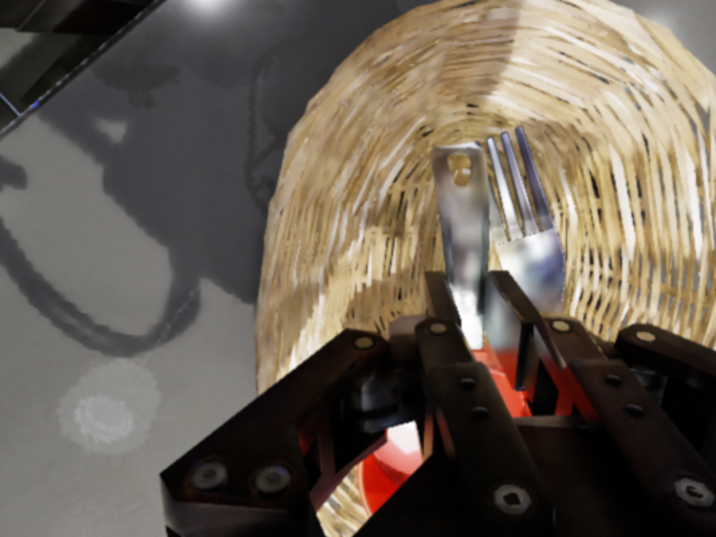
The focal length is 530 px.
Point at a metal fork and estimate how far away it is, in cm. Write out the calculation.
Pixel: (539, 257)
Edge pixels: (492, 233), (552, 216)
Size in pixels = √((552 - 492)² + (233 - 216)²) = 62 px
Physical size ≈ 2.4 cm
Distance = focal length × physical size / size in pixels = 530 × 2.4 / 62 = 20.5 cm
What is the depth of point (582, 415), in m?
0.098
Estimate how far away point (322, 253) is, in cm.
19.6
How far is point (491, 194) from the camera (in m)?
0.211
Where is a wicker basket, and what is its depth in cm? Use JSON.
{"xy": [310, 247], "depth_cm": 18.5}
